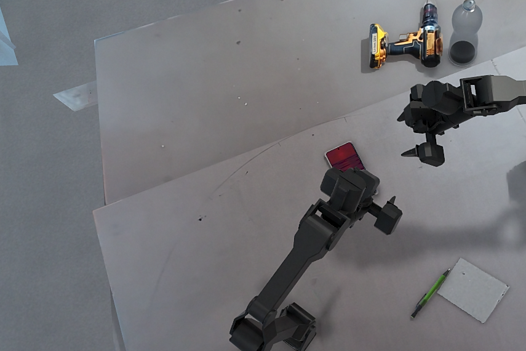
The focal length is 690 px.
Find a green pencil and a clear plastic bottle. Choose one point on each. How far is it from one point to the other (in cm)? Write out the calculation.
Green pencil: at (430, 292), depth ≈ 167.9 cm
Clear plastic bottle: at (467, 26), depth ≈ 178.3 cm
Difference across the image ≈ 68.0 cm
Depth difference = 178.3 - 167.9 = 10.4 cm
Distance = √(difference across the image² + depth difference²) = √(68.0² + 10.4²) = 68.8 cm
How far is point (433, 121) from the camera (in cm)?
147.4
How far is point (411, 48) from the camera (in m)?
1.955
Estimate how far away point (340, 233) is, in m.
1.333
